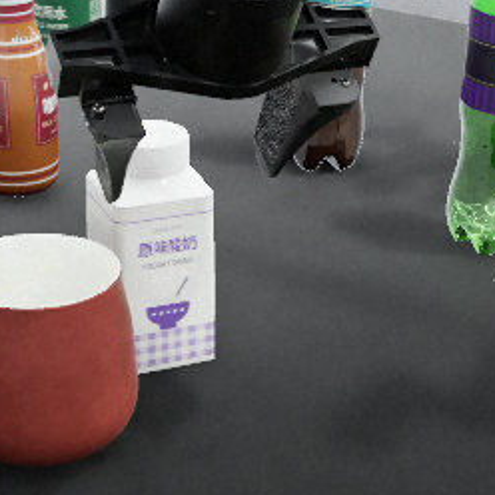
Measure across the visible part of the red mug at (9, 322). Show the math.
Actual size ≈ 11.1 cm
Edge pixels: (9, 236), (9, 463)
Size in pixels = 463 - 236 = 227 px
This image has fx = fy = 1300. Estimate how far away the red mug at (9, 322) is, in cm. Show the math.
Distance from the camera = focal length × actual size / size in pixels = 1300 × 11.1 / 227 = 63.6 cm
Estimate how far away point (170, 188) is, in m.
0.66
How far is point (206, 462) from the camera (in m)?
0.62
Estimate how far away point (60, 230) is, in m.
0.85
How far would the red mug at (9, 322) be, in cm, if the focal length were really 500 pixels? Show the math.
Distance from the camera = focal length × actual size / size in pixels = 500 × 11.1 / 227 = 24.4 cm
